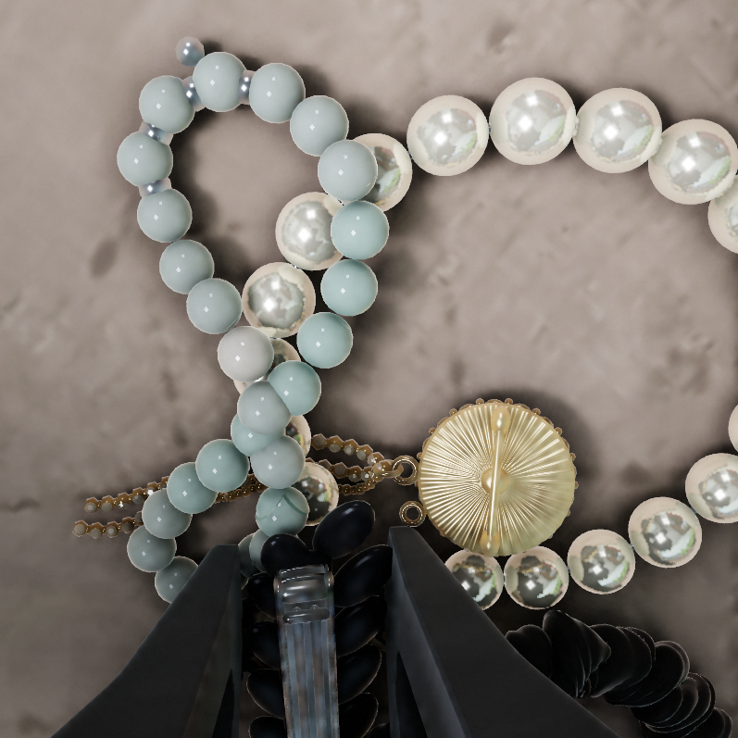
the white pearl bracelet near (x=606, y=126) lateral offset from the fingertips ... 1.2 inches to the right
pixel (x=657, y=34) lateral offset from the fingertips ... 1.5 inches to the right
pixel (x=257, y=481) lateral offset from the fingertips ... 0.3 inches to the left
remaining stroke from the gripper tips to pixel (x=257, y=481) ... 0.3 inches
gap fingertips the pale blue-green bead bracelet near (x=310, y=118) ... 2.2 inches
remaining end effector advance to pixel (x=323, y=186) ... 0.2 inches
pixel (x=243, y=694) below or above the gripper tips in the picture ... below
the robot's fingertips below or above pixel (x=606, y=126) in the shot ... below
